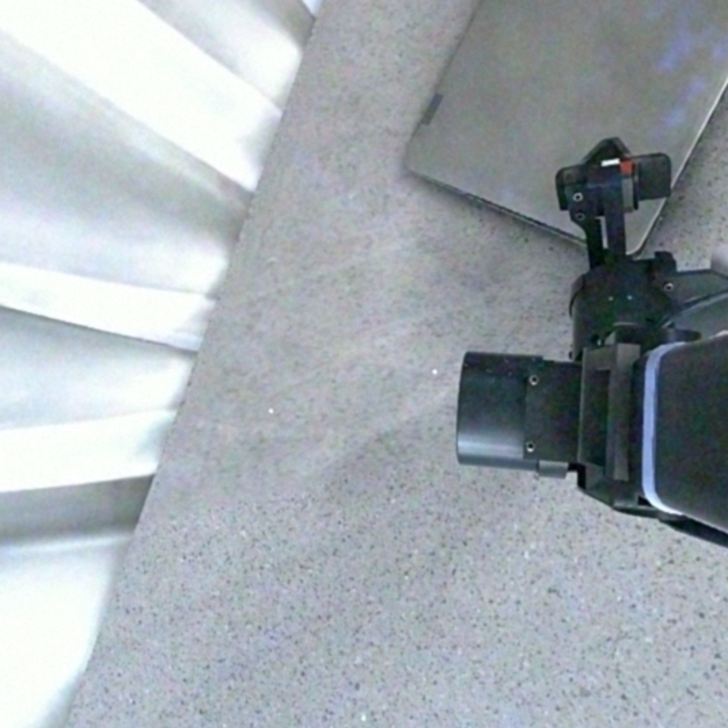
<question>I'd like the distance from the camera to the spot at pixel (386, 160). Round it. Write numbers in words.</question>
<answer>fifty-five centimetres</answer>
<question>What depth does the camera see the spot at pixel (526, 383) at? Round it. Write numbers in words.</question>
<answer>thirty centimetres</answer>
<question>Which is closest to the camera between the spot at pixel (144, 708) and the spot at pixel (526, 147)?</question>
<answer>the spot at pixel (526, 147)</answer>
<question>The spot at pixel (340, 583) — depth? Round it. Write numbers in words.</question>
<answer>fifty-three centimetres</answer>
